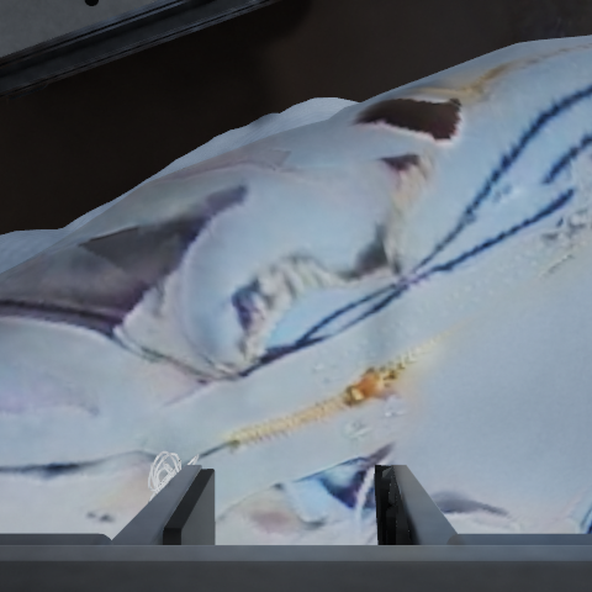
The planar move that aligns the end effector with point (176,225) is 3.3 cm left and 6.6 cm up.
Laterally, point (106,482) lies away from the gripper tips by 5.5 cm left.
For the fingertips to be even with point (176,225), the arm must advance 4.3 cm.
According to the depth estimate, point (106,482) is 24.0 cm from the camera.
